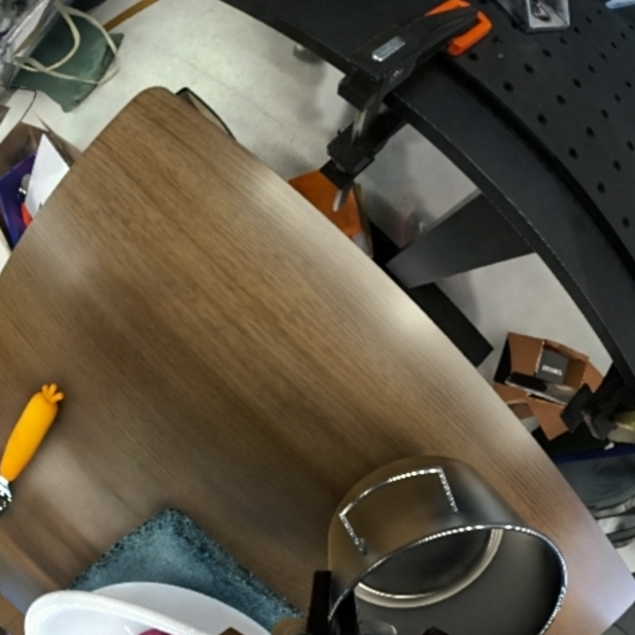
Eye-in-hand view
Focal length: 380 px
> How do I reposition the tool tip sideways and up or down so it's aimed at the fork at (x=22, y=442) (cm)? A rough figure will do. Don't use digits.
Twenty-one centimetres left, then three centimetres up
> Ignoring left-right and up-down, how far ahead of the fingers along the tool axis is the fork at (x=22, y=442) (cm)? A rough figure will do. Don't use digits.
Six centimetres
